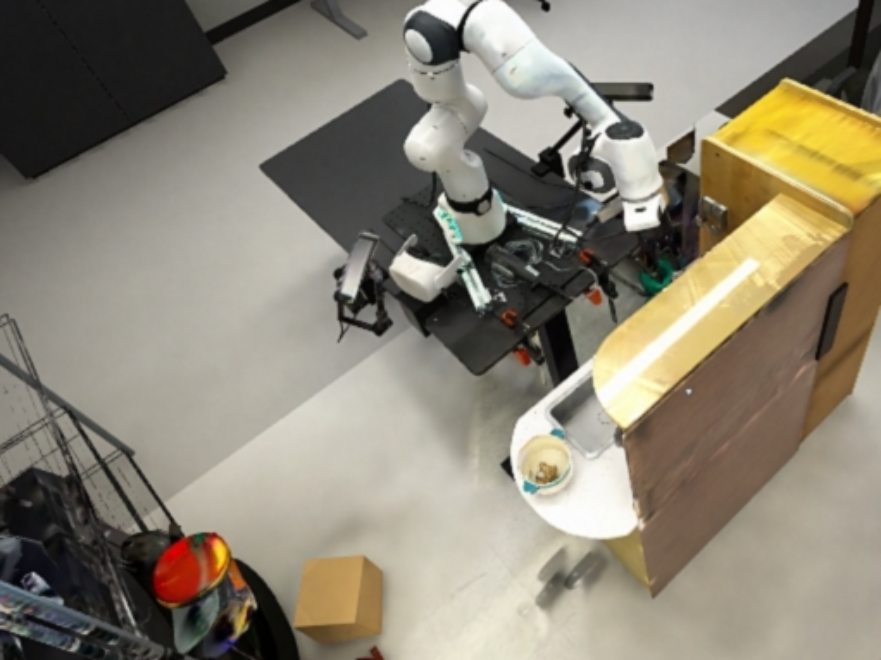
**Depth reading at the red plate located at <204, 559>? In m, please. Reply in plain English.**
1.57 m, roughly.

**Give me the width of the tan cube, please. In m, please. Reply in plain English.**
0.24 m wide.

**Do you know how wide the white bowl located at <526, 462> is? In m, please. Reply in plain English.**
It measures about 0.12 m.

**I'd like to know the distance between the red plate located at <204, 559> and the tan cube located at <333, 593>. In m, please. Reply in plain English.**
Best guess: 0.45 m.

